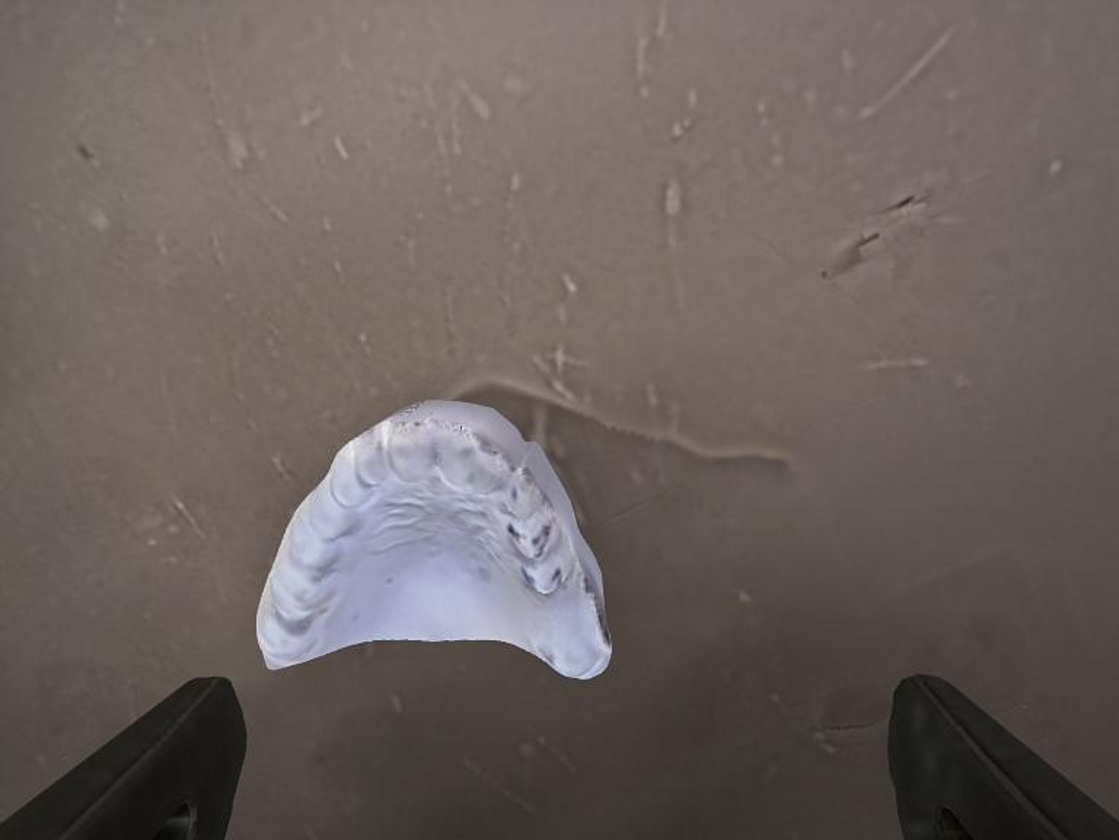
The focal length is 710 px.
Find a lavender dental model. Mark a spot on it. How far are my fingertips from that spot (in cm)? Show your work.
Where the fingertips would meet: pixel (563, 703), depth: about 9.8 cm
Lavender dental model: pixel (442, 521), depth: about 14.7 cm
Forward = object depth - fingertip depth = 14.7 - 9.8 = 4.9 cm
Right of the fingertips: about -2.5 cm
Down from the fingertips: about -1.8 cm
Straight-line distance = sqrt(forward^2 + right^2 + down^2) = sqrt(4.9^2 + (-2.5)^2 + (-1.8)^2) = 5.8 cm
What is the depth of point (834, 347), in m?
0.151
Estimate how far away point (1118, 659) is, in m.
0.163
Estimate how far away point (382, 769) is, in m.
0.174
